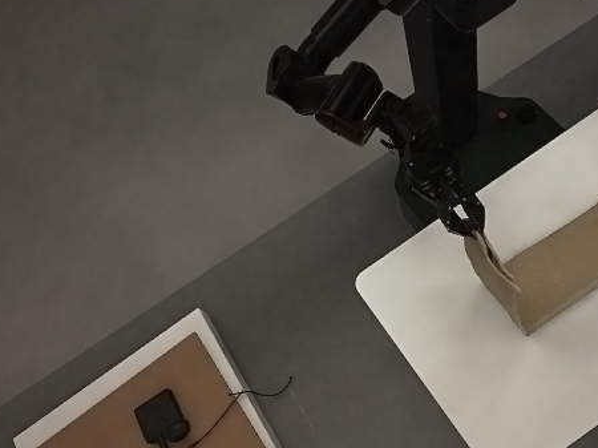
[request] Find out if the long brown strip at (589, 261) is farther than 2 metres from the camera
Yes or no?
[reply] no
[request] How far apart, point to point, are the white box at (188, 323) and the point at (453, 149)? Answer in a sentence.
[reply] The Euclidean distance from the white box at (188, 323) to the point at (453, 149) measures 1.23 metres.
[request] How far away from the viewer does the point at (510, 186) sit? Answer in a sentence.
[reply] By my estimate, the point at (510, 186) is 1.44 metres from the camera.
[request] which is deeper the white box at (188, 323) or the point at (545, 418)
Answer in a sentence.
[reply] Measured from the camera, the farther of the white box at (188, 323) and the point at (545, 418) is the white box at (188, 323).
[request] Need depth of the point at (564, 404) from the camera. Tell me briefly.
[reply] The point at (564, 404) sits 1.17 metres from the camera.
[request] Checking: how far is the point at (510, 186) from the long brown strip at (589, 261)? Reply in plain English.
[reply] Straight-line distance, the point at (510, 186) to the long brown strip at (589, 261): 0.27 metres.
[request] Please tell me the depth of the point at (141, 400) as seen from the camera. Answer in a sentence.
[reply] The range from the camera to the point at (141, 400) is 2.21 metres.
